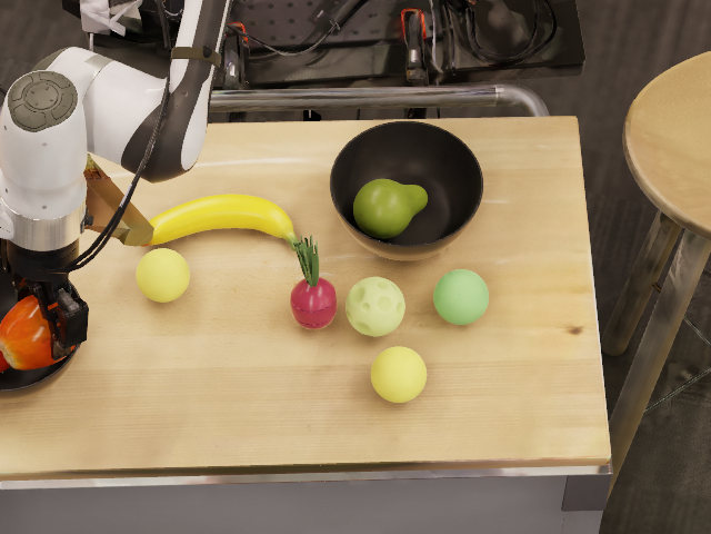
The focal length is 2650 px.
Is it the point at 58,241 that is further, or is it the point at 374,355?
the point at 374,355

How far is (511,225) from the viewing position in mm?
2989

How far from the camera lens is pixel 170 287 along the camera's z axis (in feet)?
9.46

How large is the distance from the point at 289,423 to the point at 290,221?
246 mm

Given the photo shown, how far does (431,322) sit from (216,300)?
23.9 cm

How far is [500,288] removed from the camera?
2.94 m

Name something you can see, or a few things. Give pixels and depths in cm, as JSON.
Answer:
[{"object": "yellow ball", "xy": [398, 377], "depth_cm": 281.6}, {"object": "light green ball", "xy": [371, 297], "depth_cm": 285.8}, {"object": "wooden stool", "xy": [674, 177], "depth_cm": 314.7}, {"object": "yellow banana", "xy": [180, 223], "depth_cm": 294.4}, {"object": "green pear", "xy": [382, 209], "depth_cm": 292.0}, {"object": "red radish", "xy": [317, 287], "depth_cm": 286.7}]

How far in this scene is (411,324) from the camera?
9.566 ft

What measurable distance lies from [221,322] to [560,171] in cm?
43.4

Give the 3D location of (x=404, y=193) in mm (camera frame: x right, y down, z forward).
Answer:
(55, -82, 2938)

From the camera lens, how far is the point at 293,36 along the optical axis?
3.29 metres

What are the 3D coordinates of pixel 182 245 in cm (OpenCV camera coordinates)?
(-19.3, -2.4, 296.5)

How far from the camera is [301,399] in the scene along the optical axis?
286.1cm

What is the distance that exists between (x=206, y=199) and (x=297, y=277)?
0.13m

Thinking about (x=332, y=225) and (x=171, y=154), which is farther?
(x=332, y=225)

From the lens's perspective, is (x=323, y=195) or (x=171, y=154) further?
(x=323, y=195)

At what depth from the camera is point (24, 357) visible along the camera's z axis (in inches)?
110.00

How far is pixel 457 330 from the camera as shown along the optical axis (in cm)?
291.2
